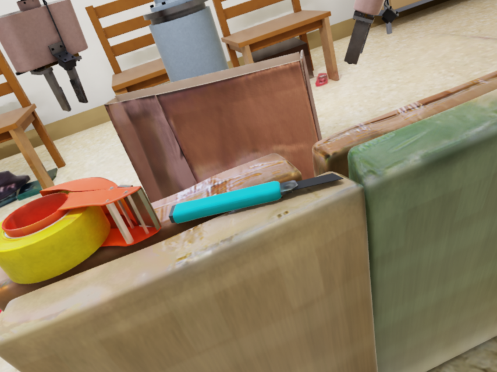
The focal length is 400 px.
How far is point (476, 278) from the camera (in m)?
0.692
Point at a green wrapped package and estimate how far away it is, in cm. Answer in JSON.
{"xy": [487, 195], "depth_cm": 53.5}
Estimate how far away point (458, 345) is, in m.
0.874
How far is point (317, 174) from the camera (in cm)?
60.7
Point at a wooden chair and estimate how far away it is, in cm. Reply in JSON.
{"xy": [242, 45], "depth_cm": 254.6}
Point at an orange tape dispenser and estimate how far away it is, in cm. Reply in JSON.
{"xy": [40, 232], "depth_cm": 44.9}
